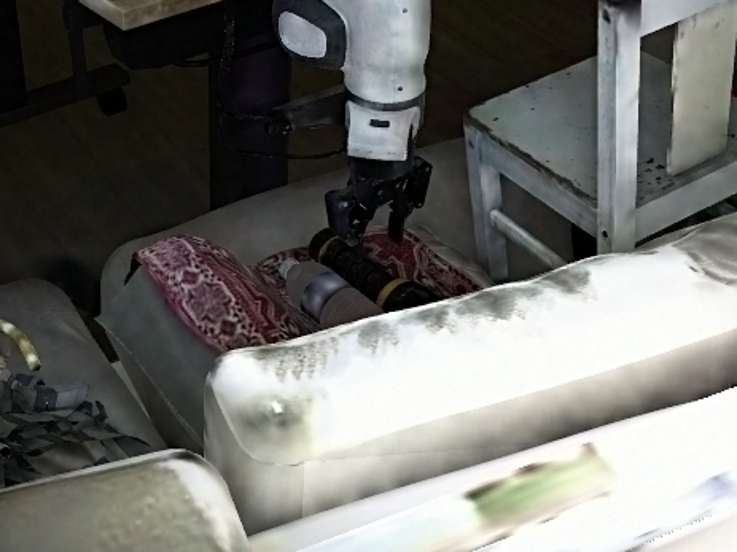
Say which is more distant from the camera: pixel (24,420) or pixel (642,43).
[A] pixel (24,420)
[B] pixel (642,43)
B
Say which is more distant from the camera: pixel (500,355) or the white chair @ (682,150).
[A] the white chair @ (682,150)
[B] pixel (500,355)
A
Say which is more distant from the camera: pixel (314,252) or pixel (0,107).
[A] pixel (314,252)
[B] pixel (0,107)
B
depth from camera for pixel (293,156)
[A] 4.7 m
[B] 1.3 m
[C] 2.4 m
[D] 8.9 m
B
In this picture, how far from the camera is pixel (721,145)?
[A] 2.3 m
[B] 1.3 m
B
Please determine how far apart the white chair @ (682,150) and pixel (500,355) are.
[A] 0.5 m
[B] 0.3 m
A
How far do you reckon pixel (293,156) is from pixel (0,107)?
[A] 1.5 m
[B] 0.3 m
[C] 0.7 m
A
